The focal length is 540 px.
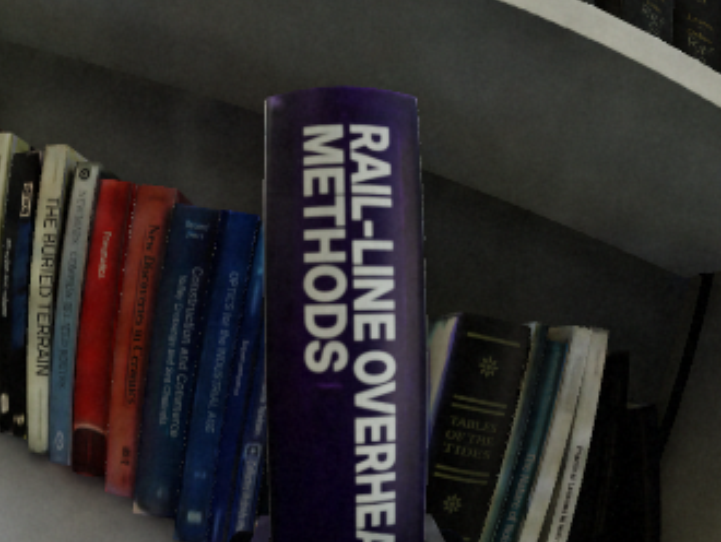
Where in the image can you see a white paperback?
[560, 523]

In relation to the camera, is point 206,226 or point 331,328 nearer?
point 331,328

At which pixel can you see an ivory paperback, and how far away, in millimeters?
(51, 232), 364 millimeters

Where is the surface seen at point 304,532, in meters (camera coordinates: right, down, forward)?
(-0.012, 0.059, 0.111)

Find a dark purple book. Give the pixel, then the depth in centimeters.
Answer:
(350, 481), 11.1 centimeters

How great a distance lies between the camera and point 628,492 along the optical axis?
368 millimetres

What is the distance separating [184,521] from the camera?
12.76 inches

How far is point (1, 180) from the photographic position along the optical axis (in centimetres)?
36.3

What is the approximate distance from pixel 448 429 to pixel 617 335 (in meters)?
0.297

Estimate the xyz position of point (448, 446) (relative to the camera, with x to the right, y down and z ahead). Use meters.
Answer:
(0.060, 0.117, 0.343)

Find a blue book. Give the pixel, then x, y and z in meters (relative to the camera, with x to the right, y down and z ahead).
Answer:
(206, 433), at (-0.100, 0.107, 0.332)

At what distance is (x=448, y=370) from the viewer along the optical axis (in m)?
0.353

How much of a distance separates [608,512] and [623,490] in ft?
0.093

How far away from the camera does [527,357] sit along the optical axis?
0.360m

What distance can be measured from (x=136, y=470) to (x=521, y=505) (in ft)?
0.911

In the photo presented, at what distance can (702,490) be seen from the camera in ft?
1.289

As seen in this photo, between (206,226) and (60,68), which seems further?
(60,68)

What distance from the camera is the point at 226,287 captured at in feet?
1.126

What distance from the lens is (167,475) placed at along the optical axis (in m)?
0.345

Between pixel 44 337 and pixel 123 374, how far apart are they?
0.072m
